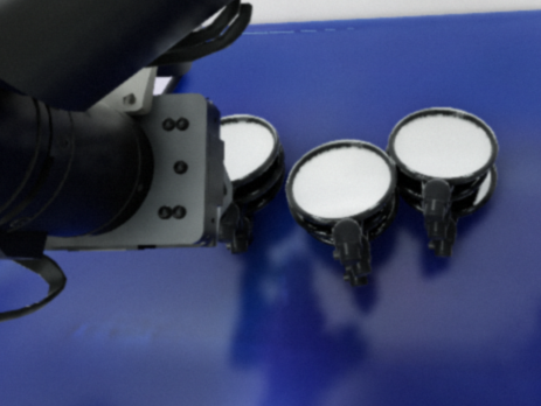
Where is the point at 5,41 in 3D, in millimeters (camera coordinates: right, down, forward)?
(-52, -34, 103)

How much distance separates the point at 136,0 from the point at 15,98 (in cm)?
5.4

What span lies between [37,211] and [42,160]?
0.064 ft

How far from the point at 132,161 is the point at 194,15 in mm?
84

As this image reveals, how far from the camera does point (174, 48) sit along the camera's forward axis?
0.453 ft

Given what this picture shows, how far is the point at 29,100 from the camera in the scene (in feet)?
0.47

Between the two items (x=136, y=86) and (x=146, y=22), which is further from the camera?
(x=136, y=86)

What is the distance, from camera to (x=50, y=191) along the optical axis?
155mm

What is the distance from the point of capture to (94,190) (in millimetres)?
171

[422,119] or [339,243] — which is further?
[422,119]

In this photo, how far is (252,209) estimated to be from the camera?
35.4 centimetres

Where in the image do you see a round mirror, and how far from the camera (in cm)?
[435, 149], 29.9 cm

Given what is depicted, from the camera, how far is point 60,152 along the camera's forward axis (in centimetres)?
15.2

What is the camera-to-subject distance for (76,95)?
0.12 m

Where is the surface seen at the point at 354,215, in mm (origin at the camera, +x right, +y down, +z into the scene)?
(59, 7, 284)

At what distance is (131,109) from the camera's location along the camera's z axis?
0.657ft

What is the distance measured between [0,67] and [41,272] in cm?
11.6

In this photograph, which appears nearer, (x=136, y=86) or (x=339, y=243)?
(x=136, y=86)
